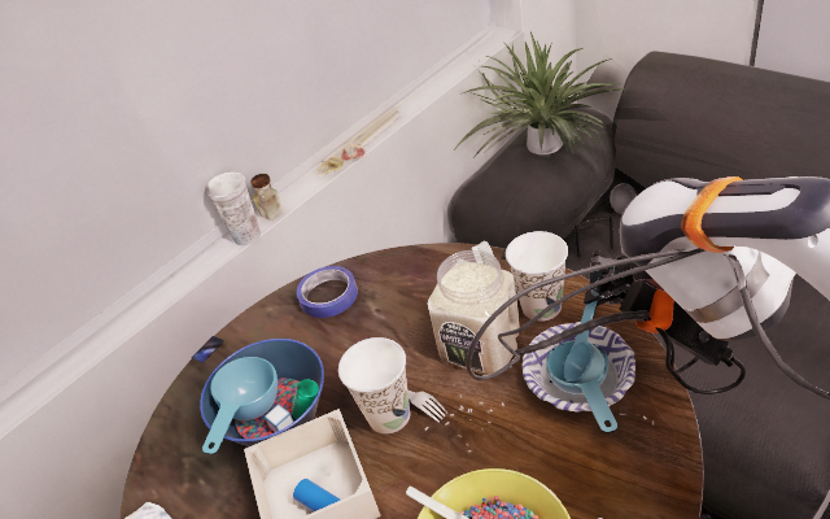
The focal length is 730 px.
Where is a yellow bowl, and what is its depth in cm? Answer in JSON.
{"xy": [512, 483], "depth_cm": 84.1}
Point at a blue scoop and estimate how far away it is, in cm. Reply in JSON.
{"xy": [582, 358], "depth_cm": 99.2}
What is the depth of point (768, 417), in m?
1.643
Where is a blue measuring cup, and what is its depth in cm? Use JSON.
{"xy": [247, 392], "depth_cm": 106.0}
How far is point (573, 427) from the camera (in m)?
0.944
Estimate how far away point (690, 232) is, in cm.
64.6
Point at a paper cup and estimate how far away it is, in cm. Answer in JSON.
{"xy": [389, 409], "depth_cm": 94.4}
